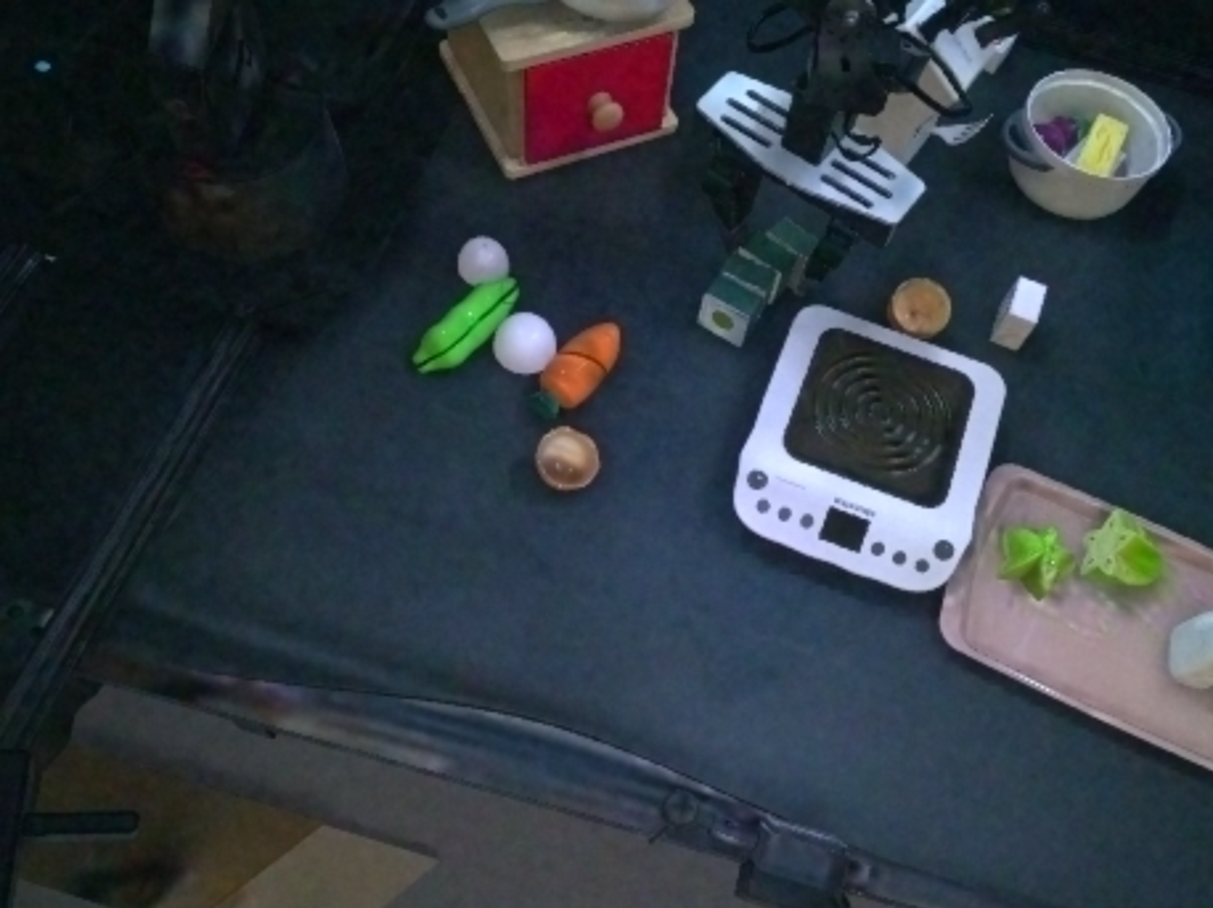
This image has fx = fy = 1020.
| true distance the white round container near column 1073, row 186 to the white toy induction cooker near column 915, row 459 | 290 millimeters |
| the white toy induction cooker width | 152 millimeters |
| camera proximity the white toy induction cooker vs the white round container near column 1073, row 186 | the white toy induction cooker |
